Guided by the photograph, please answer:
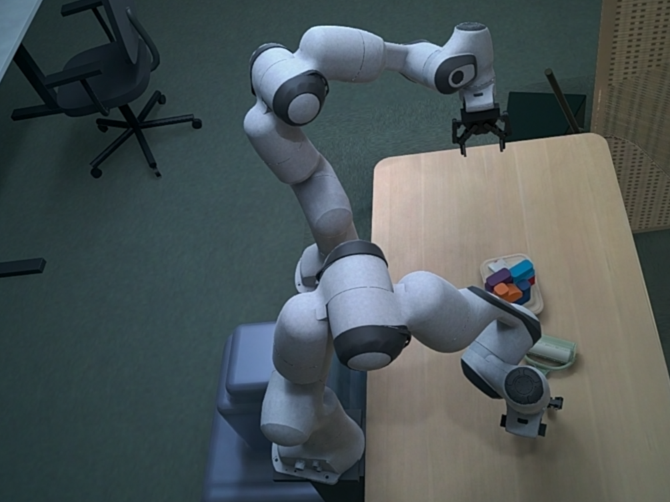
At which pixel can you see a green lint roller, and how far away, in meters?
[566, 356], 1.576 meters

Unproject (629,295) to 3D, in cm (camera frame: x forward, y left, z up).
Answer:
(167.7, -72.8, -11.0)

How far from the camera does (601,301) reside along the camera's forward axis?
1.684 meters

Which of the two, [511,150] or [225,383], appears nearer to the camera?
[225,383]

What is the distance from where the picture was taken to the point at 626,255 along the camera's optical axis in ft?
5.723

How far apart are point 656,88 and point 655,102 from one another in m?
0.055

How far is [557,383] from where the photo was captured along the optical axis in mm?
1583

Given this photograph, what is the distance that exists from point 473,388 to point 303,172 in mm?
656

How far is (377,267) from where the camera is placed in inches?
42.59

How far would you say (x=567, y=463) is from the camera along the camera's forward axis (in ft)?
4.825

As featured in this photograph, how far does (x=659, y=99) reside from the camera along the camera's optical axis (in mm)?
2034

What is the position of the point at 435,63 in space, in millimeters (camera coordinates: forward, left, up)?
(1515, -224, 420)

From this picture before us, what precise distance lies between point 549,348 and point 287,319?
771 millimetres

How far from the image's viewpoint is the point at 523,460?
149.6 centimetres

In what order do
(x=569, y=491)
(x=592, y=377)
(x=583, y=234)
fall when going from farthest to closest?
1. (x=583, y=234)
2. (x=592, y=377)
3. (x=569, y=491)

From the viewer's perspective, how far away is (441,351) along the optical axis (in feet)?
3.795

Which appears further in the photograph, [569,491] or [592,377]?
[592,377]

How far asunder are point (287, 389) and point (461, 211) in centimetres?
89.6
